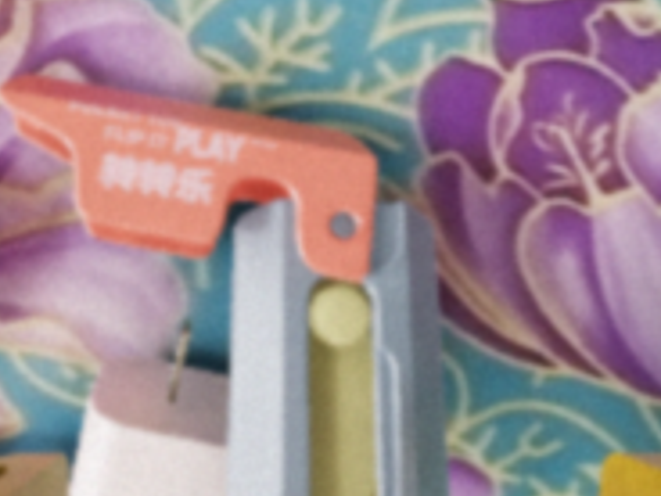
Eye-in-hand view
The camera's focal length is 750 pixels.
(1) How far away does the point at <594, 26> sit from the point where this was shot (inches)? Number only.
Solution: 6.1
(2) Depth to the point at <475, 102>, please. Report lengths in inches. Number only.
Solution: 6.1
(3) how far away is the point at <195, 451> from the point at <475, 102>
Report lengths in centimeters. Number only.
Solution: 8.7
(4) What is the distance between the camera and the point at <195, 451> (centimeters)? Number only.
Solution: 13.8
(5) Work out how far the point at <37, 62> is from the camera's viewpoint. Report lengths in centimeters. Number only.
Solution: 14.0
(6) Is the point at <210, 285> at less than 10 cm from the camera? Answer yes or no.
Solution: No.
